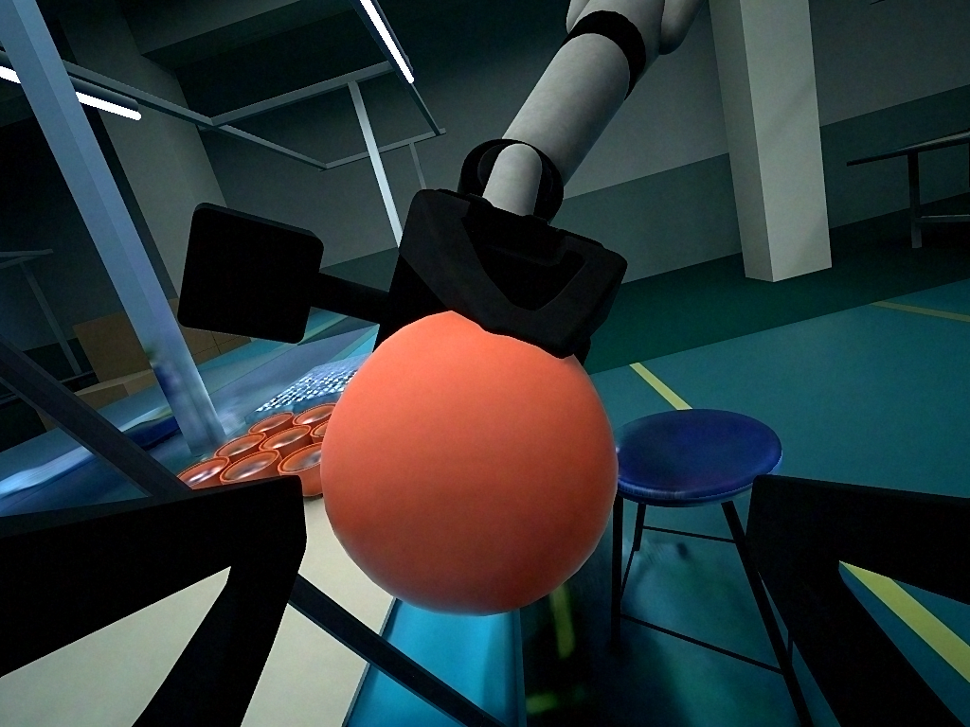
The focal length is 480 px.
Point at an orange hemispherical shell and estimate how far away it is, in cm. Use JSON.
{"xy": [430, 511], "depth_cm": 7.2}
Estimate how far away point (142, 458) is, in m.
0.117
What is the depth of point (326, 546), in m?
0.355
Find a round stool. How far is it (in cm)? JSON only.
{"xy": [672, 470], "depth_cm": 90.9}
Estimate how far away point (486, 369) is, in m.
0.075
